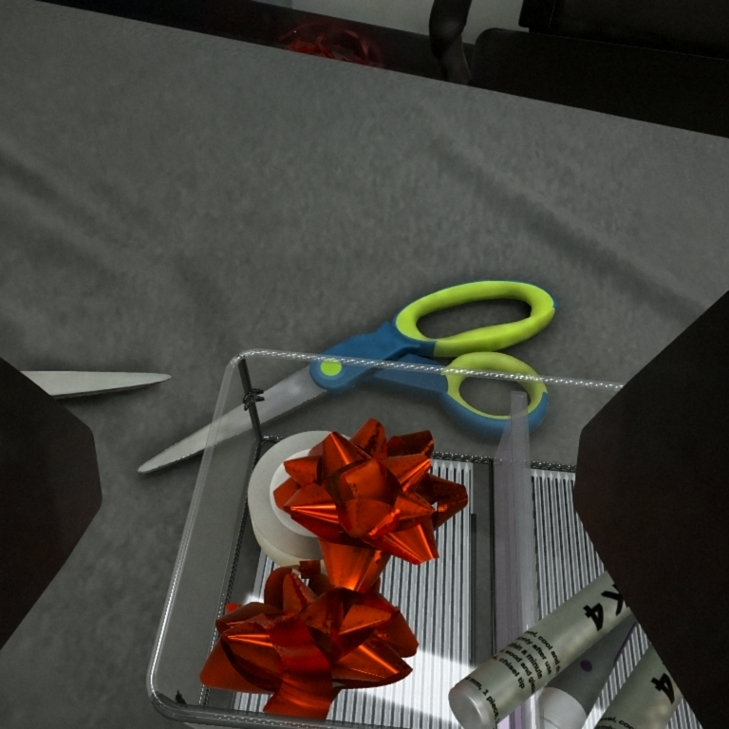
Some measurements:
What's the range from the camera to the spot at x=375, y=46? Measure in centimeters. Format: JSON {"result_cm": 177.7}
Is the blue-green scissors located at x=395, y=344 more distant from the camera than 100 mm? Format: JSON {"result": true}
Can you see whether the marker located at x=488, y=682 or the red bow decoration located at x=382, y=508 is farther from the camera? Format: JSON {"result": "red bow decoration"}
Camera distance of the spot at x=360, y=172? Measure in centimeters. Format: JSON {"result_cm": 42.7}
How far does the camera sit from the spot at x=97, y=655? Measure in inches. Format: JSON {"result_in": 10.2}
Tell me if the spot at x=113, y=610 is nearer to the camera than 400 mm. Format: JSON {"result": true}
